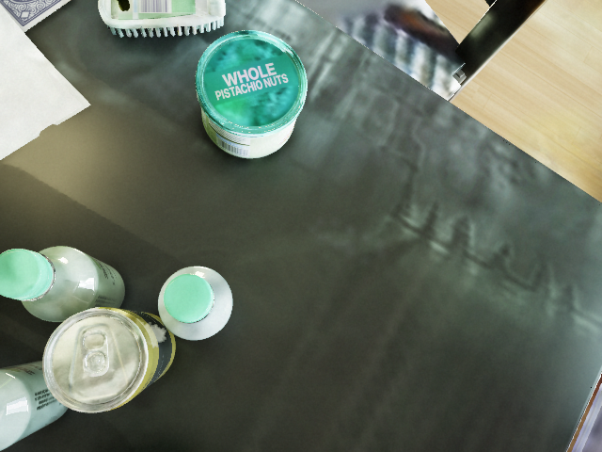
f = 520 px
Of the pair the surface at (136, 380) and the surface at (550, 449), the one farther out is the surface at (550, 449).
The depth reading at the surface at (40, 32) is 0.456 m.
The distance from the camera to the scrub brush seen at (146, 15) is 0.442 m.
